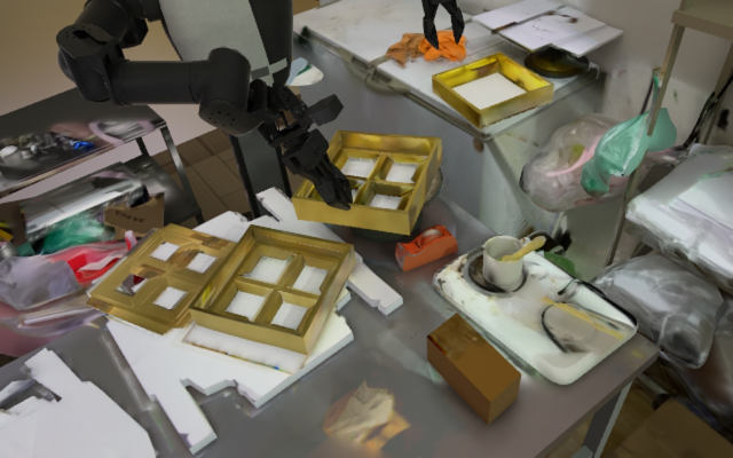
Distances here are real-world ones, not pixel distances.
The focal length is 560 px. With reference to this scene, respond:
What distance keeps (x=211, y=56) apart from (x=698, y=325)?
137.6 centimetres

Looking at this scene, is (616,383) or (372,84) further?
(372,84)

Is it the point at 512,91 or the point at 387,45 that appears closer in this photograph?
the point at 512,91

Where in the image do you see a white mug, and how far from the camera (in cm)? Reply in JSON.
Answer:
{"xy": [491, 271], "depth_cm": 114.1}

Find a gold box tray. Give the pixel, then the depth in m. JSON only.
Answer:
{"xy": [373, 220], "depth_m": 1.135}

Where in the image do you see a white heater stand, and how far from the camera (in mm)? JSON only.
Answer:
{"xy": [604, 326], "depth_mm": 1068}

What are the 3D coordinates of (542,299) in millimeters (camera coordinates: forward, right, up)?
(1126, 356, -143)

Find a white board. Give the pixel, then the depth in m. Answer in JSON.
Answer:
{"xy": [531, 38], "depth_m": 1.704}

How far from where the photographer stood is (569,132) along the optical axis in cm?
171.1

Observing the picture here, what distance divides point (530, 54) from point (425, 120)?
16.96 inches

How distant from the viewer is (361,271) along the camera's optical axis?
4.081ft

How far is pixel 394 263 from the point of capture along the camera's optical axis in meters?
1.281

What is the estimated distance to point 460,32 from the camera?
159.9 cm

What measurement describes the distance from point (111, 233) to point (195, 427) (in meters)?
1.042

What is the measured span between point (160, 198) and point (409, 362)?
122.8 centimetres

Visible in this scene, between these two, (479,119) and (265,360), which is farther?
(479,119)

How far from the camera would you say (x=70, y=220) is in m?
1.789

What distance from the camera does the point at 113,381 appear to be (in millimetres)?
1114

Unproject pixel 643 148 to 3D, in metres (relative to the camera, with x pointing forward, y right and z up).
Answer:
(1.374, 0.684, 0.200)

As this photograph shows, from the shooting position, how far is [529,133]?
1760 mm

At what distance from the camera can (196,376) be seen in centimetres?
108.0
